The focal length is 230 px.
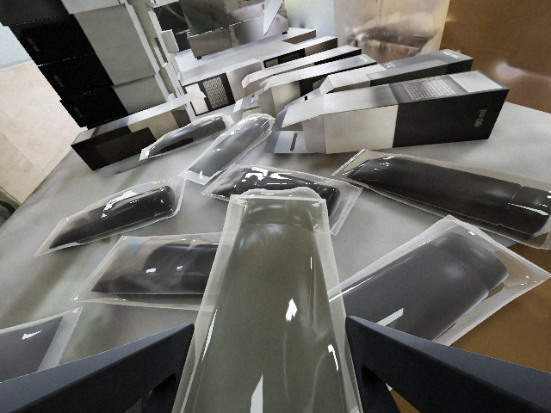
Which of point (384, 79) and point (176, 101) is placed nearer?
point (384, 79)

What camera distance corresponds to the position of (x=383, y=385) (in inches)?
2.36

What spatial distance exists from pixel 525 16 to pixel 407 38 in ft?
2.18

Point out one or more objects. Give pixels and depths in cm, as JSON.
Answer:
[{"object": "stacked box", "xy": [68, 83], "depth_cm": 39.0}, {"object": "bagged tube", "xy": [450, 183], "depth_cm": 17.4}]

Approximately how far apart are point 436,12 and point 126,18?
1.47 meters

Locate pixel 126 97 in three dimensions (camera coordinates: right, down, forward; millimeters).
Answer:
(-272, -200, 425)

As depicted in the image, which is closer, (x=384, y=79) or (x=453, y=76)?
(x=453, y=76)

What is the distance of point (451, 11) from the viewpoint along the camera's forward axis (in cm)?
102.5

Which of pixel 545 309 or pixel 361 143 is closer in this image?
pixel 545 309

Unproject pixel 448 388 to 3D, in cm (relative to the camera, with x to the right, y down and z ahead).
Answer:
(2.4, 2.5, 3.2)

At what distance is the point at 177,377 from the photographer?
0.209 feet

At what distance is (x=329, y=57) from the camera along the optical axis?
0.43 meters

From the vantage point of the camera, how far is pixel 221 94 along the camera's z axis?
1.608 feet

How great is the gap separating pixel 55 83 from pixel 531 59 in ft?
4.57

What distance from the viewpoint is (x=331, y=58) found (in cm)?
42.8

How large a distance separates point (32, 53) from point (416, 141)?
0.56 m

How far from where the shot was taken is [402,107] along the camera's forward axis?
233 mm

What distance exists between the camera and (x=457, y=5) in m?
0.99
